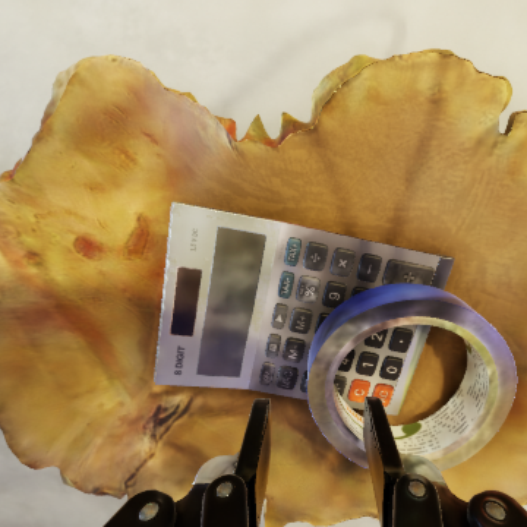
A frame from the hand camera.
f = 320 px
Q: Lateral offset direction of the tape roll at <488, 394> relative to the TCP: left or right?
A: Right.
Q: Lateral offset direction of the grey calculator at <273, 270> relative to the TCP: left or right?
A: Left.
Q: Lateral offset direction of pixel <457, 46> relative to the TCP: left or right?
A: Right.
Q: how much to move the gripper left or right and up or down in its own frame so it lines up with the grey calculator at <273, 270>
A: Left: 0.9 in, then up: 2.2 in.
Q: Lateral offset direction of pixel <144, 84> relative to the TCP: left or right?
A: Left.
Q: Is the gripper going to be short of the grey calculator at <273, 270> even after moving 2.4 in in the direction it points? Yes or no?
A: No.
